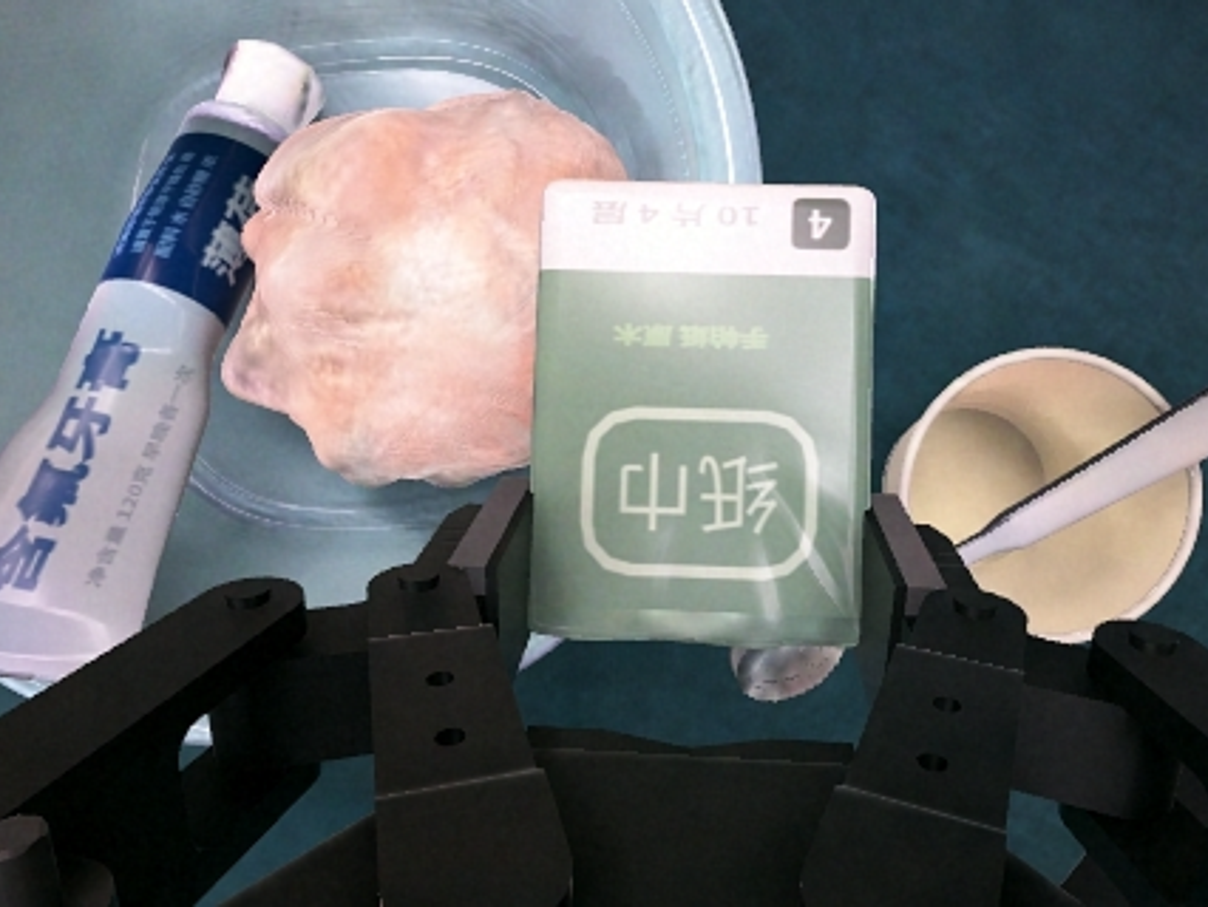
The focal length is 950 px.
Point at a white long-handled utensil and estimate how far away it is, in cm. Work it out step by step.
Location: (1084, 494)
Edge pixels: (1170, 408), (1201, 461)
Apparent size = √((1201 - 1170)² + (461 - 408)²) = 61 px
Physical size ≈ 1.4 cm
Distance = focal length · physical size / apparent size = 950 · 1.4 / 61 = 21.8 cm
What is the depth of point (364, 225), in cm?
23.9
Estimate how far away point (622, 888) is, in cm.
7.0
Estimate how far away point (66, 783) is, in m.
0.079
